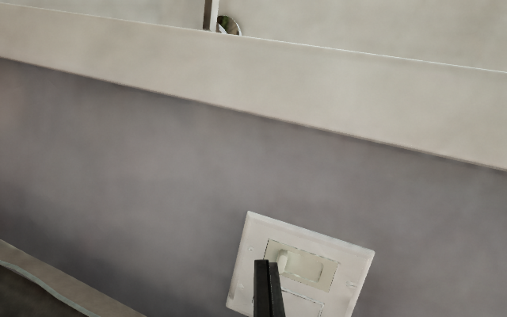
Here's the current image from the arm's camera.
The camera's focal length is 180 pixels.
Does the dimmer slider appear on the right-hand side relative to the gripper?
yes
my fingertips and the point at (x=444, y=235): how far apart (cm)?
16.5 centimetres
Which direction and how far sideways to align the fingertips with the point at (x=272, y=238) (cm)?
1.3 centimetres right
In 3D, how far are the fingertips from the point at (x=325, y=197) (cm)?
10.0 centimetres
How far forward must the end effector still travel before its fingertips draw even with the dimmer slider (cm)?
6.1 centimetres
